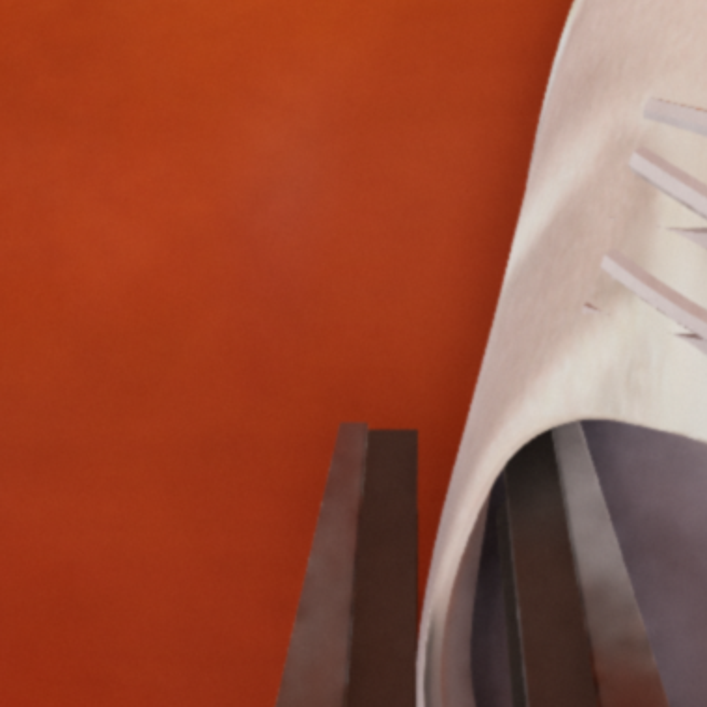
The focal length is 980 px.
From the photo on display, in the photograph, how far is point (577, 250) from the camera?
0.14 m

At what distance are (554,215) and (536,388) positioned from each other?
30 mm

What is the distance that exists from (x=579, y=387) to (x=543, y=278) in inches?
0.83

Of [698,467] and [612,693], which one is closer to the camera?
[612,693]

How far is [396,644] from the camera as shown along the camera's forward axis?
0.12 meters

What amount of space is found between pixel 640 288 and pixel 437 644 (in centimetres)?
5.1

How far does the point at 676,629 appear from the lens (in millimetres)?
156

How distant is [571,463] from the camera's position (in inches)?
5.47

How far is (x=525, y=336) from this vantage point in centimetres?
13.6

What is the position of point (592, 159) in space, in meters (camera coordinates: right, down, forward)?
(0.035, -0.029, 0.141)

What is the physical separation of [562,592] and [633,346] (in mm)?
32

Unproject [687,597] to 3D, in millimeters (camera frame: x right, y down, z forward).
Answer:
(53, 39, 156)

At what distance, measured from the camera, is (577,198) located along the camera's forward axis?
140 mm

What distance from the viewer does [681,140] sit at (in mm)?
133

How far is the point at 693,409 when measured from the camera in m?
0.12

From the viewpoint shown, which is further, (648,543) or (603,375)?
(648,543)

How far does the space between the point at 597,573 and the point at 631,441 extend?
41mm

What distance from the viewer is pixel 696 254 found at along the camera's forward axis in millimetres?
127

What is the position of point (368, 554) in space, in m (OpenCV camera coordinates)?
(0.002, 0.026, 0.129)
